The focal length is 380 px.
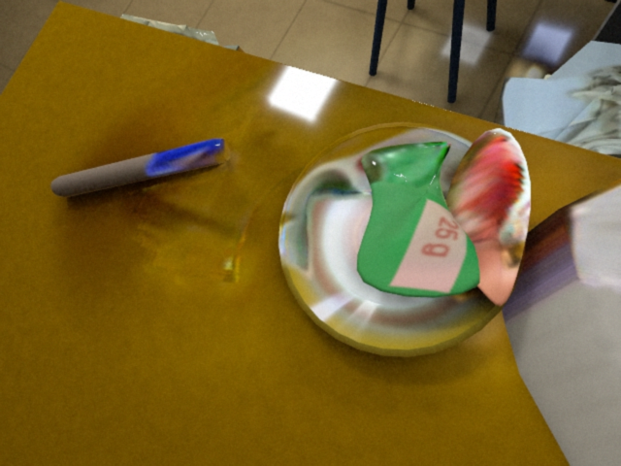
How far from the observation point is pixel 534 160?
260 mm

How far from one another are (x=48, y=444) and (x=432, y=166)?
0.348 m

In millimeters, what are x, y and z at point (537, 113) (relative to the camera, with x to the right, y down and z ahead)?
(379, -201, 638)

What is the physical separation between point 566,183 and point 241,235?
9.06 inches

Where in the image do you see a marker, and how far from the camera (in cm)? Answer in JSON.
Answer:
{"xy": [129, 174], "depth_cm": 31.7}

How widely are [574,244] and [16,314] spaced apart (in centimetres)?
42.4

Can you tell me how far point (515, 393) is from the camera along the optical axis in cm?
23.0

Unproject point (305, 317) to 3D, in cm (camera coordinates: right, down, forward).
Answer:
(-0.4, 6.0, 27.1)

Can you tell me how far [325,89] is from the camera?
311mm

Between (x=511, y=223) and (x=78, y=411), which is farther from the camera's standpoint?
(x=78, y=411)

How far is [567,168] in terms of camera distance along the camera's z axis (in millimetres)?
254

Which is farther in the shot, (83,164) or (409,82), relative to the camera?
(409,82)

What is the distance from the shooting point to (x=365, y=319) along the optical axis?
24.7 cm

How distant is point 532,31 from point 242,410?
135.7 centimetres

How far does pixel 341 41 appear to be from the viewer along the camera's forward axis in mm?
1303

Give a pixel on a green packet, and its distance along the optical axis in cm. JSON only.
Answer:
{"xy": [408, 222], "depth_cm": 22.6}

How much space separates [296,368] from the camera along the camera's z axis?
26.4 centimetres

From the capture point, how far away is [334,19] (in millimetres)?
1330

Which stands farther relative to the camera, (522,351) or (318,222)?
(318,222)

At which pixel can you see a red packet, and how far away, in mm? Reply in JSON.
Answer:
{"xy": [473, 193], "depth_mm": 224}
